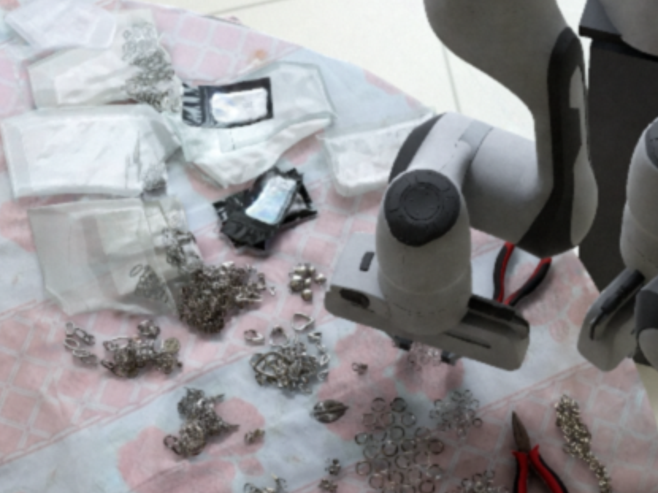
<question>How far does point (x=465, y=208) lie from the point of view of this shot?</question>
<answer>7.8 feet.</answer>
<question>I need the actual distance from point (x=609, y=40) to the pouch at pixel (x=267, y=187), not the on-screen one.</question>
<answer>1.3 feet.</answer>
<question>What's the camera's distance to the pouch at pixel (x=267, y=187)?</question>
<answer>8.9 feet.</answer>
